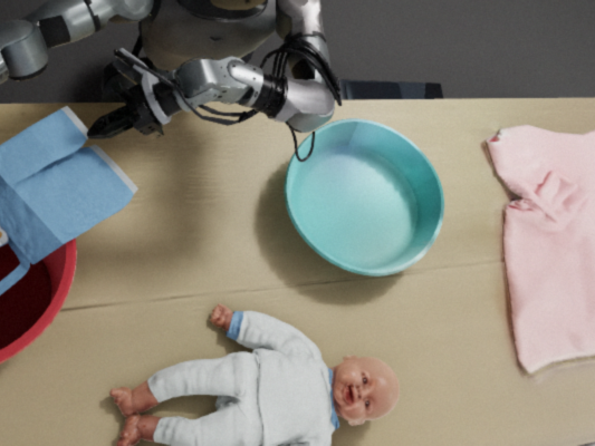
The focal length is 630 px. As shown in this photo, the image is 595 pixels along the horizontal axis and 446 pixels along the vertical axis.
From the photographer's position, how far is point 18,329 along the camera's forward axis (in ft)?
3.472

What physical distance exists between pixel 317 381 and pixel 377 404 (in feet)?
0.366

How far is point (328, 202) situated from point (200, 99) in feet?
1.691

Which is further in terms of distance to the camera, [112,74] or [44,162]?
[112,74]

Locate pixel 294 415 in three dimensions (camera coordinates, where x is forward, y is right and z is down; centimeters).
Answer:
(108.7, -0.6, 33.5)

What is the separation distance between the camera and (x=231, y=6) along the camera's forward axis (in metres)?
0.910

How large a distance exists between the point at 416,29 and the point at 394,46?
14.0 cm

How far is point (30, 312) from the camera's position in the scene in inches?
42.20

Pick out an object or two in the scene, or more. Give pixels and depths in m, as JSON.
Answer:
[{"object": "light blue cloth", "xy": [13, 210], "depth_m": 0.837}, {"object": "turquoise basin", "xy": [355, 172], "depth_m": 1.355}, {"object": "baby doll", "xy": [268, 383], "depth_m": 1.092}]

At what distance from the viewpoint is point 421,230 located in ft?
4.328

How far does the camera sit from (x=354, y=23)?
2.417m

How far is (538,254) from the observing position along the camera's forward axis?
1.430 m

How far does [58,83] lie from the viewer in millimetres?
1989

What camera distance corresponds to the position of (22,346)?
0.796 metres

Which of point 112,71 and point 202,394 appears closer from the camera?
point 202,394

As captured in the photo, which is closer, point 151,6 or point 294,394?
point 151,6

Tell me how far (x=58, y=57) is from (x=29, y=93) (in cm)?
16.0

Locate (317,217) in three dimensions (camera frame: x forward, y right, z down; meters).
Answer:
(1.295, 0.041, -0.010)
